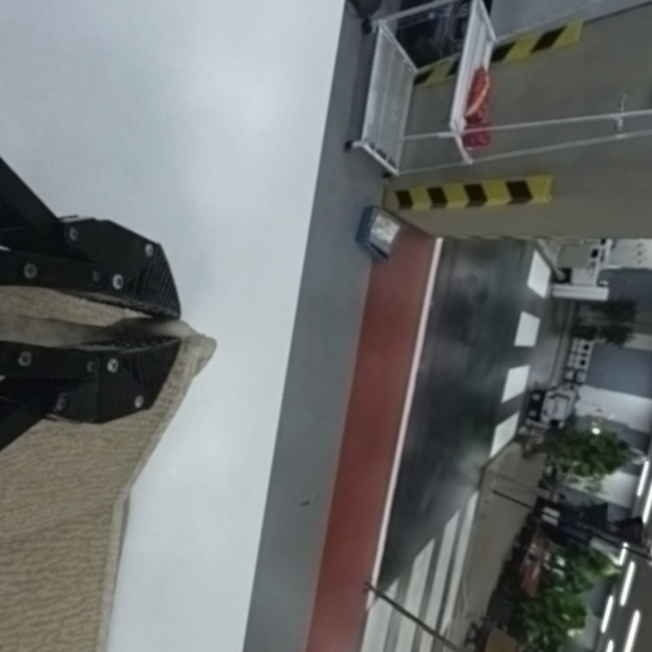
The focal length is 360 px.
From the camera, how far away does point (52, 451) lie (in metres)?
0.187

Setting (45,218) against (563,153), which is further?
(563,153)

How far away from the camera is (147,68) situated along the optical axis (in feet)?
0.932

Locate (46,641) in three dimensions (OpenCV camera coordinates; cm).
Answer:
(-22.8, 25.6, 26.5)

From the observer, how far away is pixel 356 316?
2077 millimetres

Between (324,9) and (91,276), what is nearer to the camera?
(91,276)

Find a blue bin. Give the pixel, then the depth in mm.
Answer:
[382, 237], 1964 mm

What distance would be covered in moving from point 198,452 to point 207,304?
6.42 inches

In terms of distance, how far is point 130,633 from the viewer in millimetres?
346

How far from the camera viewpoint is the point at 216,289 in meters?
0.365

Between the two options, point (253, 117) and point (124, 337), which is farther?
point (253, 117)

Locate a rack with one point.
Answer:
(387, 135)

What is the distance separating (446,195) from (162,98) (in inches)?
70.90

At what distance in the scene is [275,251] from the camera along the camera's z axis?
42.2 cm

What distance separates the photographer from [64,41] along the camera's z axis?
241mm

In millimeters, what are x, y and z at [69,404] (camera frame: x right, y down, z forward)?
(-77, 24, 102)

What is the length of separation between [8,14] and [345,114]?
1.721 m

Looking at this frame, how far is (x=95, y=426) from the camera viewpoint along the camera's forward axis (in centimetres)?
19.6
